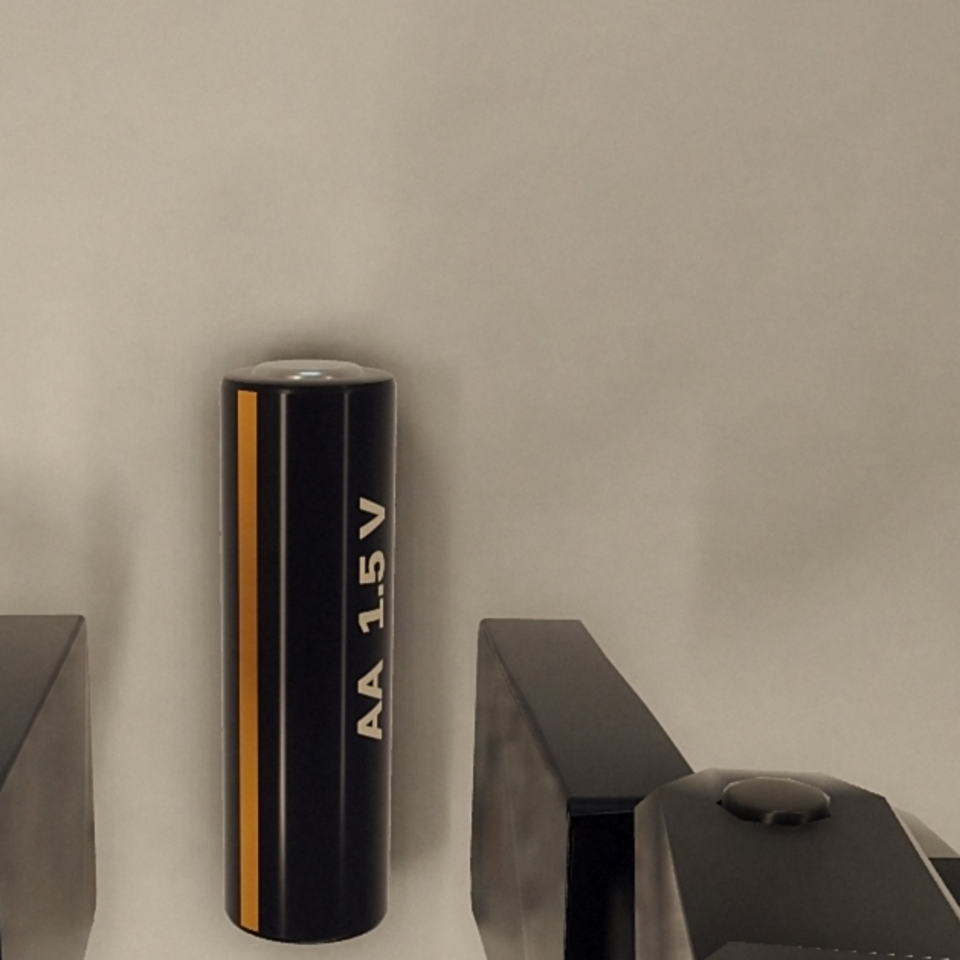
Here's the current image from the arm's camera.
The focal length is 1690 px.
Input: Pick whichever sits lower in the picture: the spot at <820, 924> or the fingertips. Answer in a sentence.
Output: In the picture, the spot at <820, 924> appears lower than the fingertips.
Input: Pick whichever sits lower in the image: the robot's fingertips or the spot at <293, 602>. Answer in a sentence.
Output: In the image, the robot's fingertips appear lower than the spot at <293, 602>.
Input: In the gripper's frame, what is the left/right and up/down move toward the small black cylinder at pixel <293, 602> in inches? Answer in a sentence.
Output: The gripper is lined up with the small black cylinder at pixel <293, 602> once it moves 0.0 in right and 0.3 in up.
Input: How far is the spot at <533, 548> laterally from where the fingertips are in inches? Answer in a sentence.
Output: The sideways correction needed to align the end effector with the spot at <533, 548> is 0.9 in right.
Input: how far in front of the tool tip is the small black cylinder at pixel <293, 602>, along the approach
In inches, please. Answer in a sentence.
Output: In the pointing direction, the distance still to close between the jaws and the small black cylinder at pixel <293, 602> is 0.8 in.
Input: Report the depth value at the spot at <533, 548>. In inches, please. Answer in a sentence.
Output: The image puts the spot at <533, 548> at a depth of 5.9 in.
